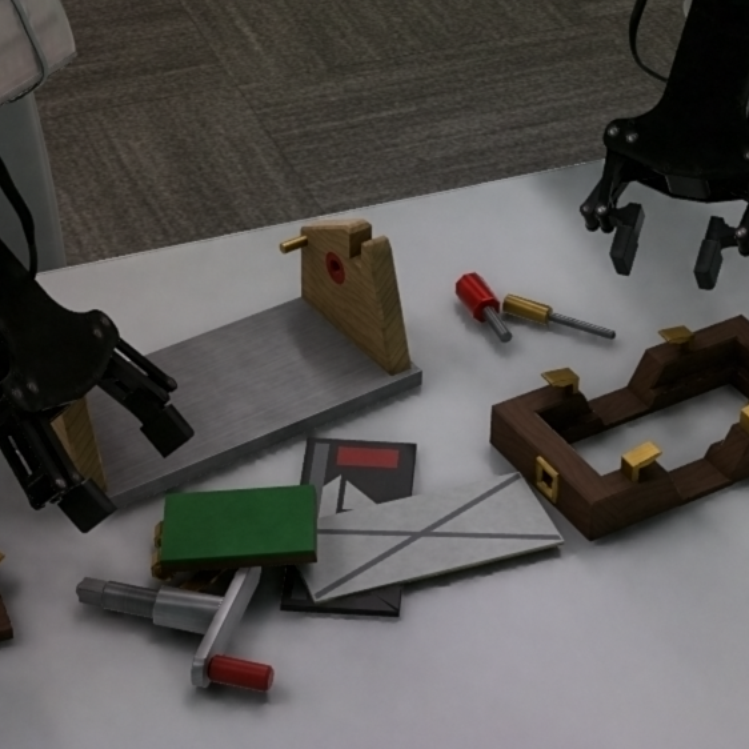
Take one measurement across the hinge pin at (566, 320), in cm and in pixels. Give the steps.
Real size ≈ 6.5 cm
Endpoints: (504, 302), (615, 335)
Size in the image = √((615 - 504)² + (335 - 302)²) = 116 px
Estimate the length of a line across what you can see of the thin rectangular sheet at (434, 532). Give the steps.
Real size ≈ 12.6 cm
Endpoints: (296, 566), (542, 506)
Size in the image = √((542 - 296)² + (566 - 506)²) = 253 px
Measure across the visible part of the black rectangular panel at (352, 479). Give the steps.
Real size ≈ 5.5 cm
Endpoints: (301, 476), (413, 483)
Size in the image = √((413 - 301)² + (483 - 476)²) = 112 px
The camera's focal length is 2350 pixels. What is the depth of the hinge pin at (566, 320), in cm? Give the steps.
Distance from the camera = focal length · real size / size in the image = 2350 · 6.5 / 116 = 131.7 cm
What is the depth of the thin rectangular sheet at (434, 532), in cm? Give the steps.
Distance from the camera = focal length · real size / size in the image = 2350 · 12.6 / 253 = 117.0 cm
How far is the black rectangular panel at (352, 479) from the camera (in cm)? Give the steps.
Distance from the camera = focal length · real size / size in the image = 2350 · 5.5 / 112 = 115.4 cm
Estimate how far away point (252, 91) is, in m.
2.94
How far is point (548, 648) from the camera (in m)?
1.07
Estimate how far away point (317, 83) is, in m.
2.96
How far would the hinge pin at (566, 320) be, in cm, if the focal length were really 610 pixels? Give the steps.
Distance from the camera = focal length · real size / size in the image = 610 · 6.5 / 116 = 34.2 cm
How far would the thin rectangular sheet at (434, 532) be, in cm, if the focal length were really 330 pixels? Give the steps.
Distance from the camera = focal length · real size / size in the image = 330 · 12.6 / 253 = 16.4 cm
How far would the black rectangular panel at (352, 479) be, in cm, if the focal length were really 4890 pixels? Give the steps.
Distance from the camera = focal length · real size / size in the image = 4890 · 5.5 / 112 = 240.1 cm
